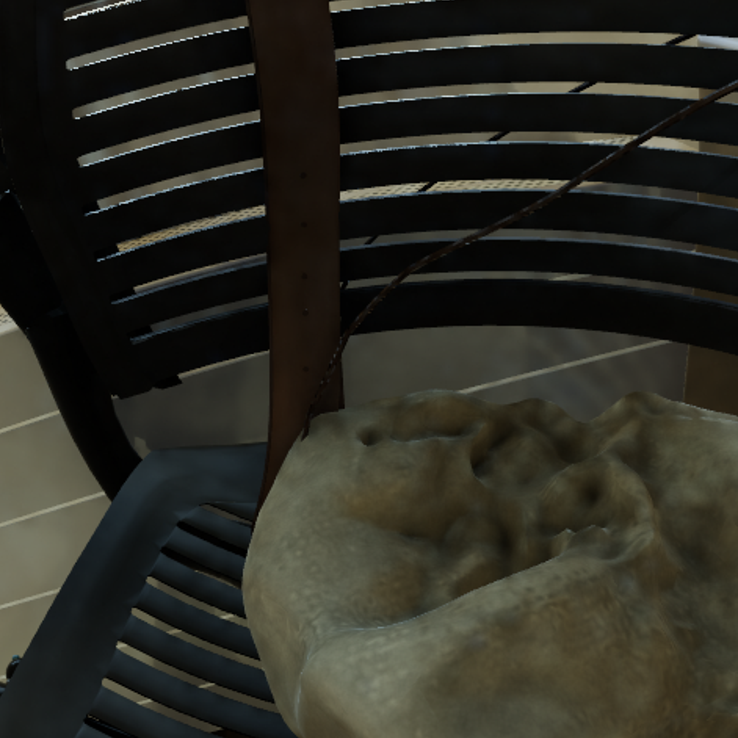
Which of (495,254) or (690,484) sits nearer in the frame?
(690,484)

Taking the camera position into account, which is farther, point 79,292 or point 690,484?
point 79,292

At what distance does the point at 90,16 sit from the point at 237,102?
8.7cm

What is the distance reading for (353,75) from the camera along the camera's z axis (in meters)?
0.39

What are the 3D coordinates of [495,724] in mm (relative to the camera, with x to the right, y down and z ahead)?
(46, 119, 256)

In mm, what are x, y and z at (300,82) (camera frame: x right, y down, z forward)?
(-30, -139, 376)

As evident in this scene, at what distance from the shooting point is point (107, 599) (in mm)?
423

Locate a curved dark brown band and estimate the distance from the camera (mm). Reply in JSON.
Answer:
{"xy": [300, 49], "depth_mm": 368}

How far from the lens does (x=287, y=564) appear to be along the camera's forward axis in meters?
0.35

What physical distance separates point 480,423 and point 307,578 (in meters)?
0.13

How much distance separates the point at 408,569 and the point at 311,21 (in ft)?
0.84

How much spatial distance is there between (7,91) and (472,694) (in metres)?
0.35

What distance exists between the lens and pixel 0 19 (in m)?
0.35

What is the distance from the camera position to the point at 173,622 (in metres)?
0.43

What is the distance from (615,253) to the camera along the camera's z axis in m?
0.39

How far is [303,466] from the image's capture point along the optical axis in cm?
39.9

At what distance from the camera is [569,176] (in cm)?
38.3
